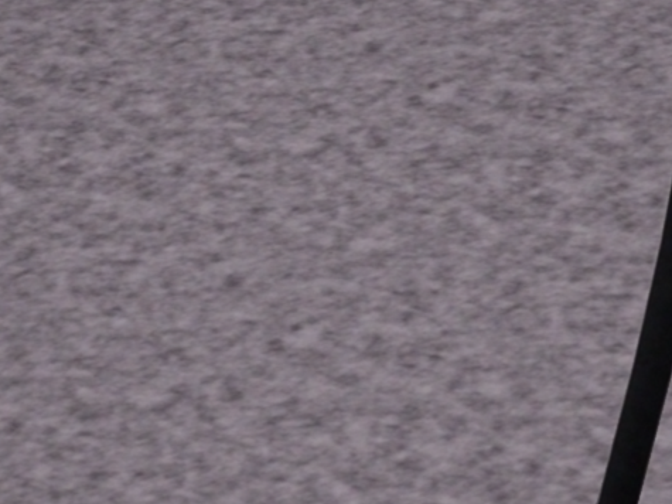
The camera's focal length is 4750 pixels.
By my estimate, the point at <160, 70> is 1.61 meters from the camera.
By my estimate, the point at <597, 465> is 1.37 meters from the camera.
By my estimate, the point at <604, 200> is 1.51 meters from the camera.
By my estimate, the point at <389, 358> is 1.43 meters from the camera.
By my estimate, the point at <58, 276> is 1.50 meters from the camera.
By my estimate, the point at <113, 436> is 1.41 meters from the camera.
